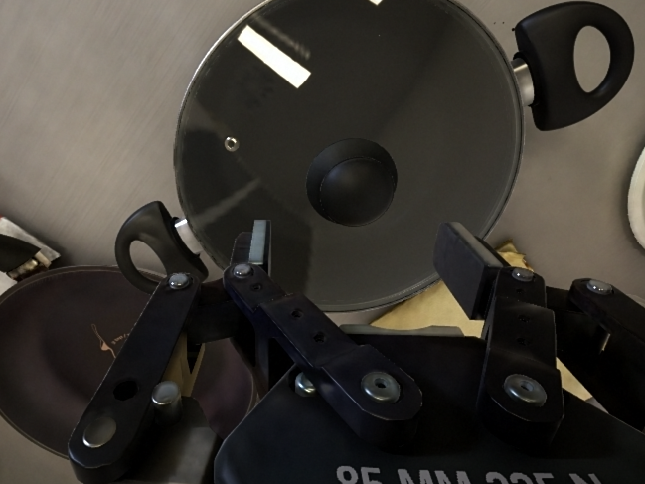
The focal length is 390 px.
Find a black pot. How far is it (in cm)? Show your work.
Location: (545, 27)
Endpoints: (558, 3), (591, 116)
Size in the image = sqrt((591 - 558)^2 + (116 - 3)^2) = 118 px
Actual size: about 7.9 cm
Depth = focal length * actual size / size in the image = 390 * 7.9 / 118 = 26.1 cm
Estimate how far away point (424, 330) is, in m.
0.097
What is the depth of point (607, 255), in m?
0.435
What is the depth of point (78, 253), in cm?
43.5
